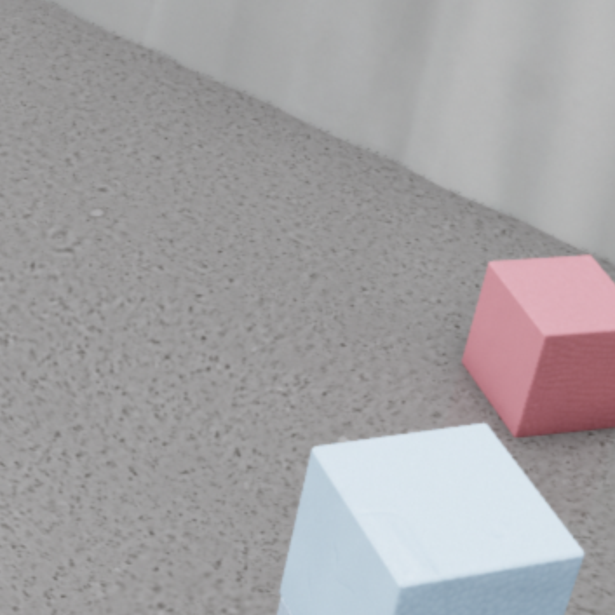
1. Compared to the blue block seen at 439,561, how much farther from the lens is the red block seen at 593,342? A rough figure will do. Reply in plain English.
31 centimetres, approximately.
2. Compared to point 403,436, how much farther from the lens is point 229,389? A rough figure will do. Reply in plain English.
28 centimetres, approximately.
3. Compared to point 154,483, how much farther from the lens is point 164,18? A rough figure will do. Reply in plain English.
29 centimetres, approximately.
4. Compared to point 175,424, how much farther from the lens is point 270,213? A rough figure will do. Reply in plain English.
15 centimetres, approximately.
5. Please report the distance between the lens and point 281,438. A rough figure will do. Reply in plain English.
Depth: 80 centimetres.
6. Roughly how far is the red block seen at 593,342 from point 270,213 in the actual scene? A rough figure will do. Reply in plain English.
Best guess: 20 centimetres.
